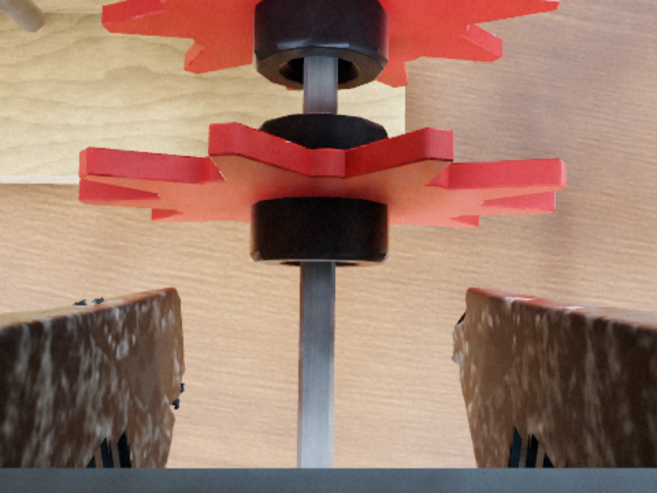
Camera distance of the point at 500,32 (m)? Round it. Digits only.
0.19
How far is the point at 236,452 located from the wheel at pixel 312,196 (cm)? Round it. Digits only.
10
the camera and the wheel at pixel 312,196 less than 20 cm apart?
yep
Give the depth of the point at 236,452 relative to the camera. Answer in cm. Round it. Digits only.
18
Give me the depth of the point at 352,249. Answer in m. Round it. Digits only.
0.11
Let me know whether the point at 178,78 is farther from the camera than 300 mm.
nope
